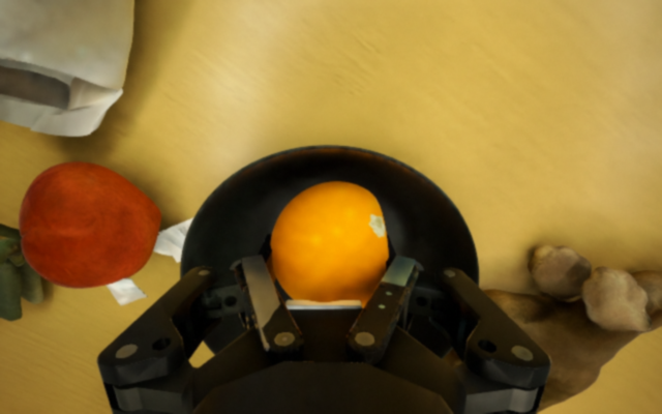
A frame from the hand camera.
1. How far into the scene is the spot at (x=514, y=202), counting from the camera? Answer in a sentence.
Its depth is about 23.2 centimeters.
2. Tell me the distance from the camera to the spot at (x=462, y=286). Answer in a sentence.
I'd estimate 13.4 centimeters.
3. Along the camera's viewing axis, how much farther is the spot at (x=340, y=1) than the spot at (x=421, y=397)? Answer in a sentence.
That's about 12.6 centimeters.
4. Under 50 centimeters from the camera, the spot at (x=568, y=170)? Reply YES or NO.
YES
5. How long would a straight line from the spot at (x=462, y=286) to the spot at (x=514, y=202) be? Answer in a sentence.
That's roughly 13.1 centimeters.
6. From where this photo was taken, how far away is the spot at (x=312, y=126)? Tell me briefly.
Depth: 21.6 centimeters.
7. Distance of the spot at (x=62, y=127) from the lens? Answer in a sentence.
I'd estimate 18.6 centimeters.
